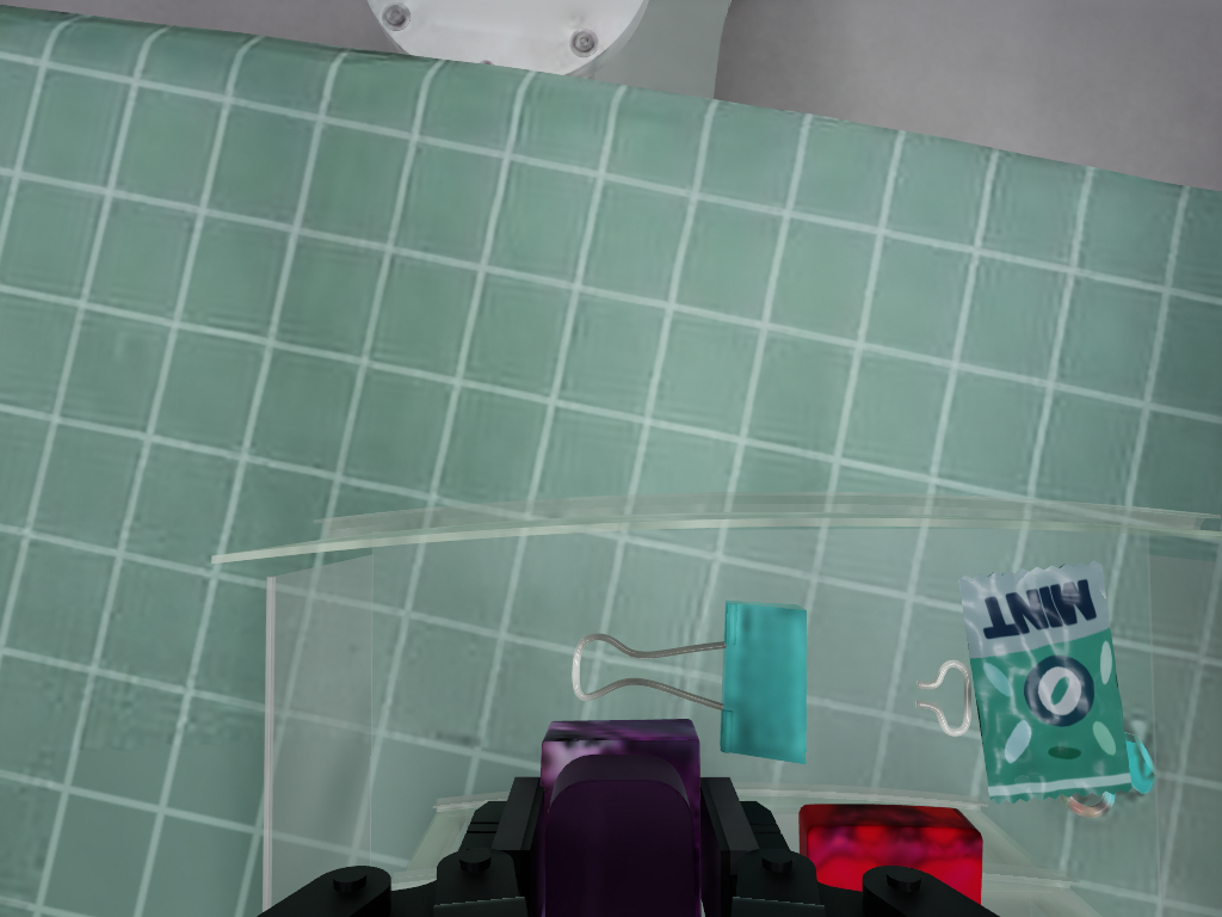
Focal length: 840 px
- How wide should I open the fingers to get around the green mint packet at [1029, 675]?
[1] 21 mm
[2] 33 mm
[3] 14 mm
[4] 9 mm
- 2
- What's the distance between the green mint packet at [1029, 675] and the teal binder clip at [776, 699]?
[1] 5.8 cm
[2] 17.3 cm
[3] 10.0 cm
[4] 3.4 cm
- 1
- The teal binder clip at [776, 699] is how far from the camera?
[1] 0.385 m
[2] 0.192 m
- 2
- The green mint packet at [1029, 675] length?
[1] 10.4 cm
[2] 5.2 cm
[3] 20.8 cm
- 2
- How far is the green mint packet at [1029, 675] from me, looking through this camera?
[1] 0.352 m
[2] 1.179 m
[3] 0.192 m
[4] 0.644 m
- 3
